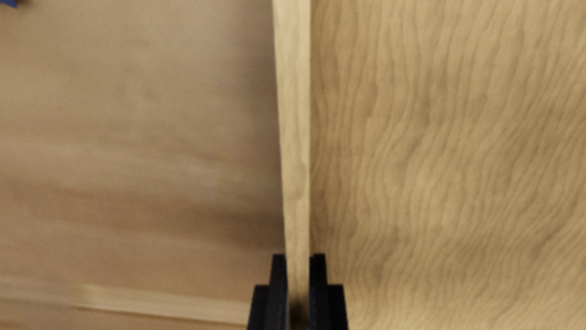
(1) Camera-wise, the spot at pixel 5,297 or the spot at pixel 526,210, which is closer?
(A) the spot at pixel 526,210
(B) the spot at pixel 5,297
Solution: A
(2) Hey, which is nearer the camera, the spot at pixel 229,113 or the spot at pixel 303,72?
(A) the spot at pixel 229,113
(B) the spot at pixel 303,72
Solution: B
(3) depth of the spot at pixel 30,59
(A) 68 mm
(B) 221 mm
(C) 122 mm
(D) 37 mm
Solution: C
